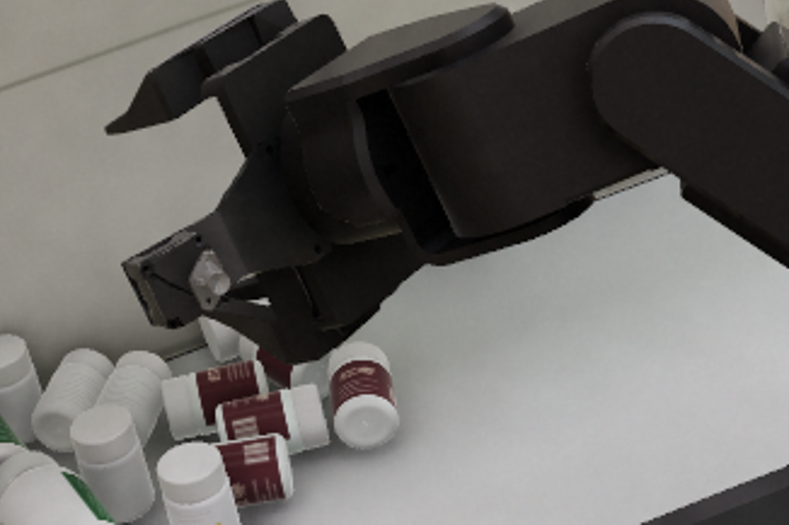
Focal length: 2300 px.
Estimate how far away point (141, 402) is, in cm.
121.0
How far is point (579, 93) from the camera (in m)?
0.746
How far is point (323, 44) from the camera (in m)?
0.852
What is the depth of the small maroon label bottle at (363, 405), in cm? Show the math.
Actual span ≈ 4.8 cm
Edge pixels: (355, 356), (370, 447)
Apparent span = √((370 − 355)² + (447 − 356)²) = 92 px
Depth = focal length × actual span ÷ apparent span = 2300 × 4.8 ÷ 92 = 120.0 cm
